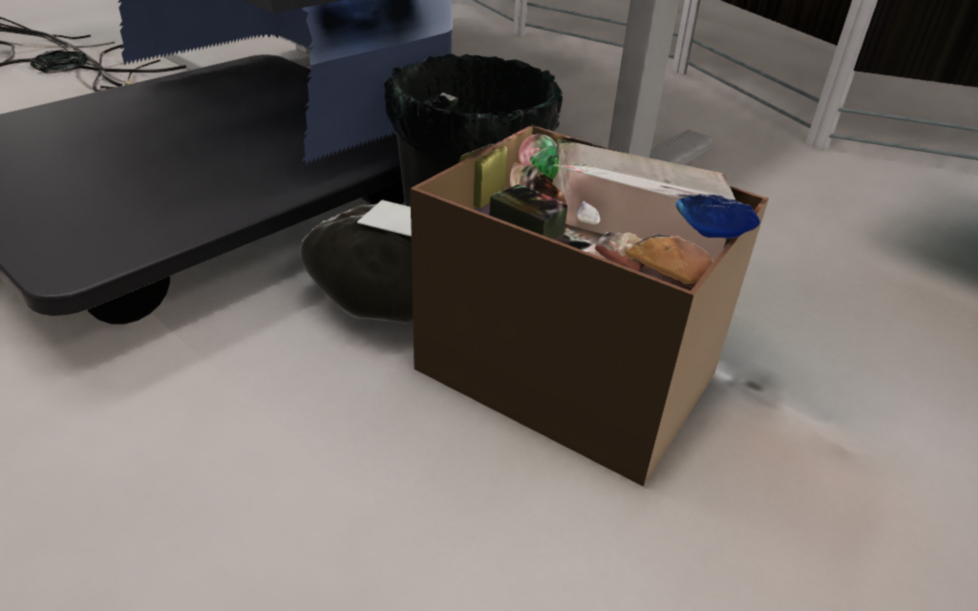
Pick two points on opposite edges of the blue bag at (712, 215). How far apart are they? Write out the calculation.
Real size ≈ 7.9 cm
Edge pixels: (680, 214), (759, 218)
Apparent size = √((759 - 680)² + (218 - 214)²) = 79 px
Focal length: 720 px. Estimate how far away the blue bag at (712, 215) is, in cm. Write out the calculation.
Depth = focal length · real size / apparent size = 720 · 7.9 / 79 = 72.0 cm
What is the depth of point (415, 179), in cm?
106.8
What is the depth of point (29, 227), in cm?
97.8
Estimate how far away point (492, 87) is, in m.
1.161
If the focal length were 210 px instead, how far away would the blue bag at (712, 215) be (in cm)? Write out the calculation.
Depth = focal length · real size / apparent size = 210 · 7.9 / 79 = 21.0 cm
